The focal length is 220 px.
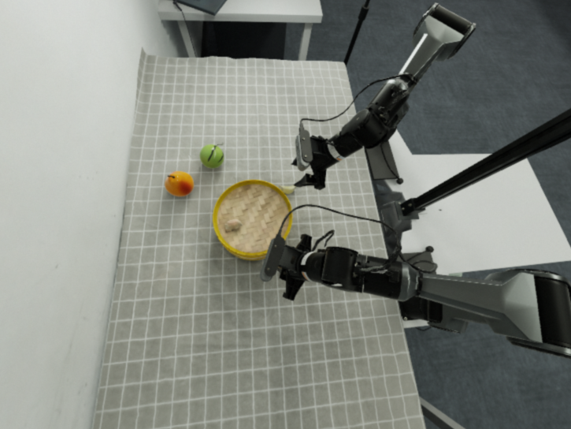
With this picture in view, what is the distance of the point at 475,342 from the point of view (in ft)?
4.487

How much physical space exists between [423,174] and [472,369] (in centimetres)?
129.9

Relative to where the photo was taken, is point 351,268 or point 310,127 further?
point 310,127

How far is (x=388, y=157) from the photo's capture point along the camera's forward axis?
81.9 centimetres

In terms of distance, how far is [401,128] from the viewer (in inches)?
71.91

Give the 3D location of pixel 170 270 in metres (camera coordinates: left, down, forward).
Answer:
(0.325, 0.158, 0.631)

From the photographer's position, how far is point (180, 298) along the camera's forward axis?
61.2cm

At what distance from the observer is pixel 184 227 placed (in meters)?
0.671

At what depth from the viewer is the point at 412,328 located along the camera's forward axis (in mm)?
1359

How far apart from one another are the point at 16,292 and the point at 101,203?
0.871 feet

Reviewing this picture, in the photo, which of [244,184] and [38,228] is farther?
[244,184]

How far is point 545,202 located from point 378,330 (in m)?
0.849

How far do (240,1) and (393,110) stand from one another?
1.111 meters

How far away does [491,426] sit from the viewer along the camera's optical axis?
4.080 feet

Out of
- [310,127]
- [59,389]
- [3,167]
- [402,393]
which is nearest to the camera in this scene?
[3,167]

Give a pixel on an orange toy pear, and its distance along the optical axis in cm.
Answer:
[175, 180], 62.4 cm

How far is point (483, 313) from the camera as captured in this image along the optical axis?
0.934 ft

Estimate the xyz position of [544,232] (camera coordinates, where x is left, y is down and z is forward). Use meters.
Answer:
(-0.941, 0.063, 0.807)

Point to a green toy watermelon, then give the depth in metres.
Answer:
(213, 159), 0.682 metres
